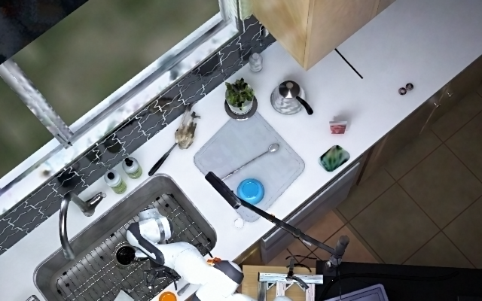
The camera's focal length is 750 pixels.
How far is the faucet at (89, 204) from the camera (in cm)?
307.5
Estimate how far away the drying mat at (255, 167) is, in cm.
329.2
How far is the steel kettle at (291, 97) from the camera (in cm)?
327.1
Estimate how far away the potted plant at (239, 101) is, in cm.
335.3
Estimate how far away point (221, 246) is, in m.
3.126
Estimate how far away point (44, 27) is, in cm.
207.2
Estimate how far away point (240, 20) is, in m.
2.947
